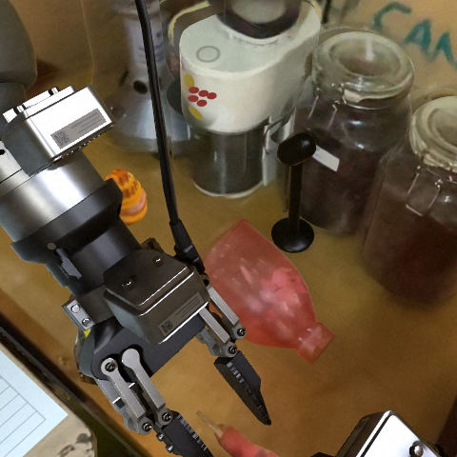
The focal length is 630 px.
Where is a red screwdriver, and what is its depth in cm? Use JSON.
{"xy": [235, 441], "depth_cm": 41.4}
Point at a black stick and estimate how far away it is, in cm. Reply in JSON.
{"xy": [291, 154], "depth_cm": 63.1}
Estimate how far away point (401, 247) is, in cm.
63.5
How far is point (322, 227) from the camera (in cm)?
73.8
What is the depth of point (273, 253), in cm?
61.1
